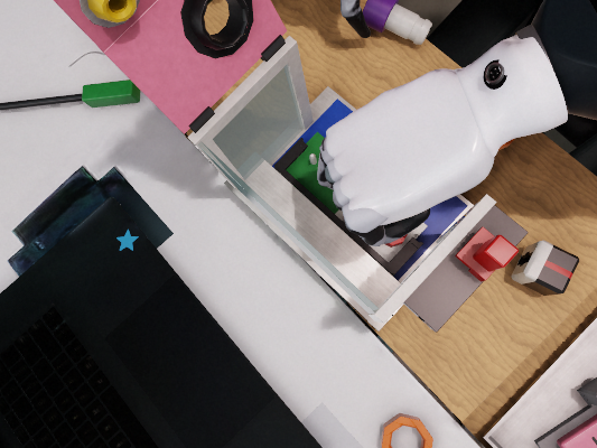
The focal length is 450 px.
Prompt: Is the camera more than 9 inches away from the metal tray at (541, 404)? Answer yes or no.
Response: Yes.

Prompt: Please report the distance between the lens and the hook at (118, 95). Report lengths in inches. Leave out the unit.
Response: 18.7

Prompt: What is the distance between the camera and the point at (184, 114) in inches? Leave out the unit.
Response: 12.0

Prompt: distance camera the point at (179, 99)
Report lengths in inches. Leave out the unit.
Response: 11.7

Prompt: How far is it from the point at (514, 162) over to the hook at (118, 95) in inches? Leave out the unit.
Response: 16.2

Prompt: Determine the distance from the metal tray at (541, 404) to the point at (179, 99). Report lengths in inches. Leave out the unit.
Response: 16.1

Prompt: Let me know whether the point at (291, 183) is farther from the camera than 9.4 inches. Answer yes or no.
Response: Yes.

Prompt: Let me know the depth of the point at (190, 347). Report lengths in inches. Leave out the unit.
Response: 16.5

